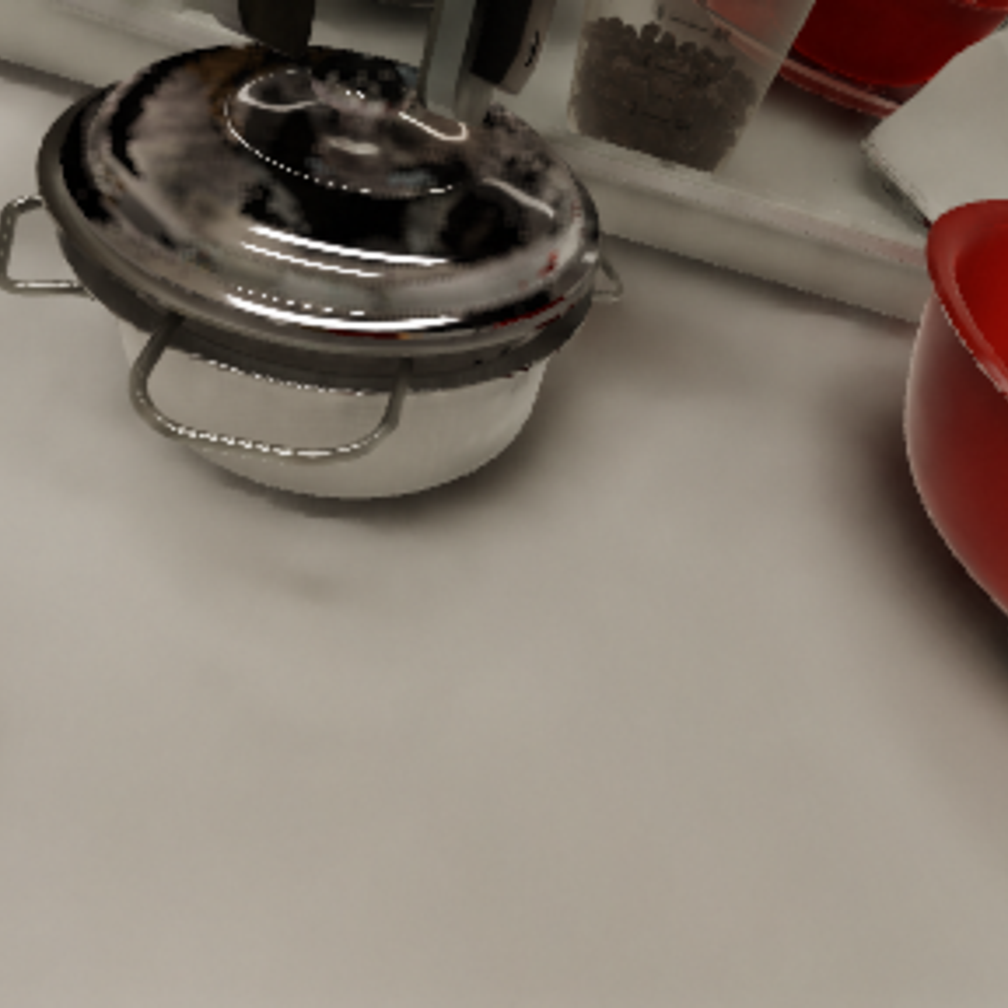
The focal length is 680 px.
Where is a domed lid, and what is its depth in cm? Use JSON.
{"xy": [239, 229], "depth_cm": 10.1}
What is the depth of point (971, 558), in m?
0.151
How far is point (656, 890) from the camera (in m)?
0.106
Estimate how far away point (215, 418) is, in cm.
12.0
